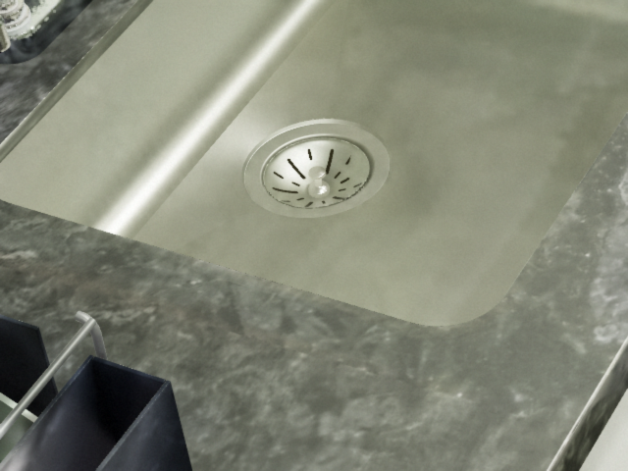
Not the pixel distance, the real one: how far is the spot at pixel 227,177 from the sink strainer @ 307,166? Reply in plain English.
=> It comes to 0.07 m.
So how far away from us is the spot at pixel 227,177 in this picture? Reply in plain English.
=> 1.68 m.
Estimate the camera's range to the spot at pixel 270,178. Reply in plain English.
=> I'd say 1.69 m.
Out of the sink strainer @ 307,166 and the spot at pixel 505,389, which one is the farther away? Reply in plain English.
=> The sink strainer @ 307,166 is the more distant one.
